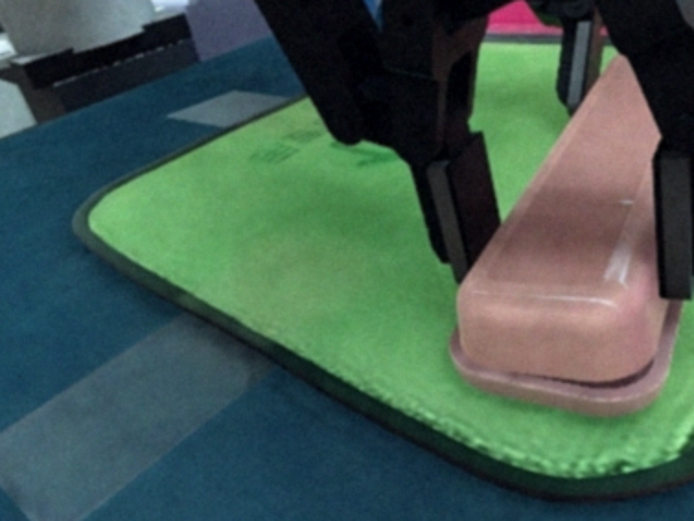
In this photo, of the clear tape at (107, 416) and the point at (503, 92), the one closer to the camera is the clear tape at (107, 416).
Ranking the point at (595, 78) and the point at (74, 105) by depth, the farther comes out as the point at (74, 105).
Seen from the camera, the point at (551, 269) lies at a depth of 0.143 m.
